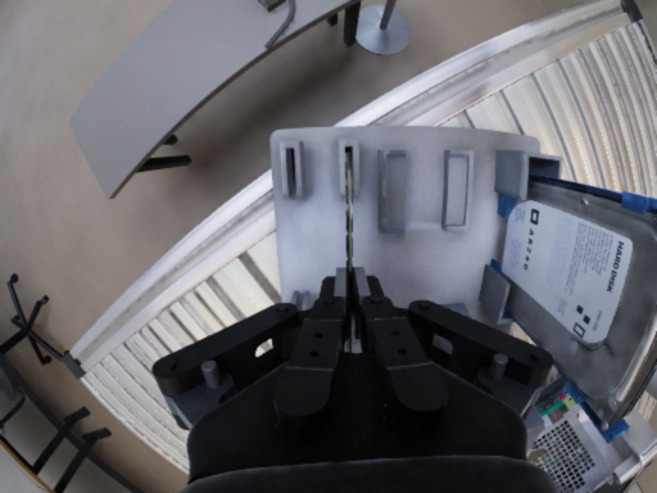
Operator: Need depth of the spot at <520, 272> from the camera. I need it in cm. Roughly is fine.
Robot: It's about 17 centimeters away.
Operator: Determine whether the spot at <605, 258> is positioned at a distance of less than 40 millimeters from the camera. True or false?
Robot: false
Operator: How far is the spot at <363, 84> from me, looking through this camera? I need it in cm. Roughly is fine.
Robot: The camera is 76 centimeters from the spot at <363, 84>.
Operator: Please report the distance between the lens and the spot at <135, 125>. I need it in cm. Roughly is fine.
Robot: Close to 47 centimeters.
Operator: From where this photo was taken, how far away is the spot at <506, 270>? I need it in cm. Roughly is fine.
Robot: Close to 19 centimeters.
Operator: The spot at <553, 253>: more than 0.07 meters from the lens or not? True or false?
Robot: true
